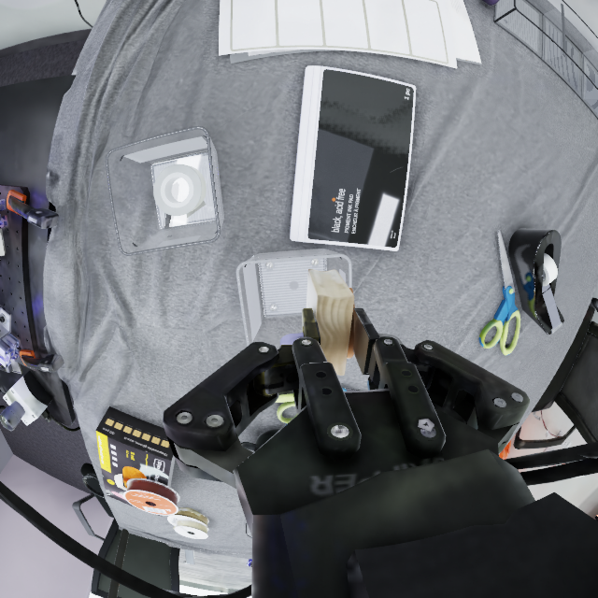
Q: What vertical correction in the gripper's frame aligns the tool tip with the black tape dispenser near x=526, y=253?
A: 2.3 centimetres up
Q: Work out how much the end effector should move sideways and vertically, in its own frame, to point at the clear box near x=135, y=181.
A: 18.0 centimetres to the left, 9.5 centimetres up
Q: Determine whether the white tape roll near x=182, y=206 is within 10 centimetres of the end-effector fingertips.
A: no
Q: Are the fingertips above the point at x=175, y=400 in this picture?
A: yes
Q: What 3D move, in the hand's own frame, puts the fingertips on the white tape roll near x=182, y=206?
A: 13.4 centimetres to the left, 6.3 centimetres up, 13.8 centimetres forward
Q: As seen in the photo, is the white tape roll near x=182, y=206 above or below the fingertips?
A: above
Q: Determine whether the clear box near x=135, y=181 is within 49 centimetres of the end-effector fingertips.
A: yes
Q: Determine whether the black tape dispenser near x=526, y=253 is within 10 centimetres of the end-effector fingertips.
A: no
